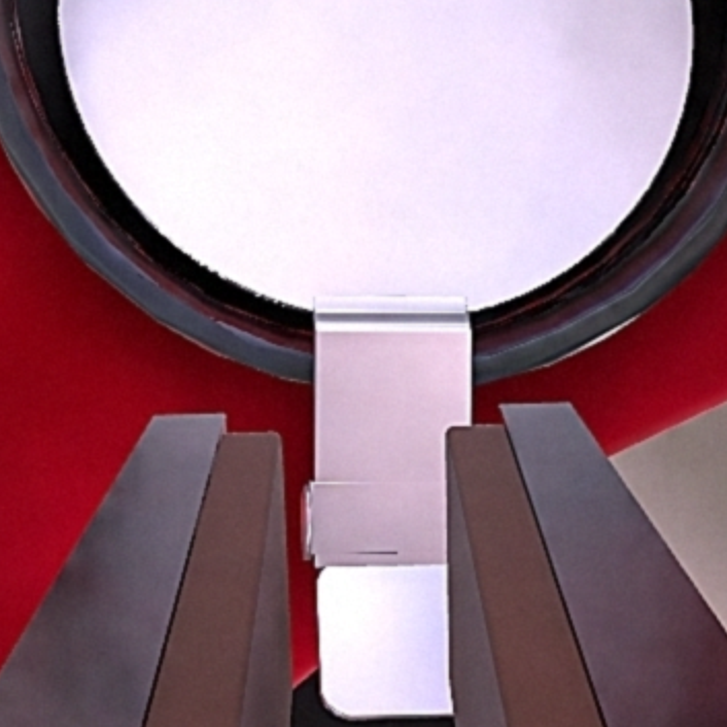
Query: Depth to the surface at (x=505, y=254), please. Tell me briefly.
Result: The z-distance from the camera to the surface at (x=505, y=254) is 136 mm.
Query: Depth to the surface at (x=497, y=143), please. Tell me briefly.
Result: The z-distance from the camera to the surface at (x=497, y=143) is 138 mm.
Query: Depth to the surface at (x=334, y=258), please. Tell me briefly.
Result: The z-distance from the camera to the surface at (x=334, y=258) is 134 mm.
